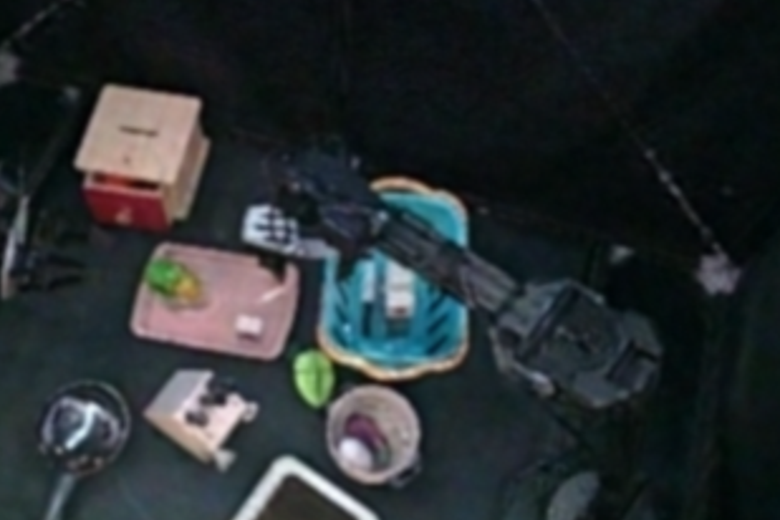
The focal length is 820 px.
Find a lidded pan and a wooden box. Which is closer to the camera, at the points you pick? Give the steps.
Lidded pan: pixel (66, 420), depth ≈ 103.0 cm
Wooden box: pixel (150, 152), depth ≈ 118.0 cm
Comparison: 103.0 < 118.0
Answer: lidded pan
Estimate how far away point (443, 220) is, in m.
1.138
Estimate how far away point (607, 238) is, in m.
1.223
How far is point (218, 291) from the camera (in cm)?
118.9
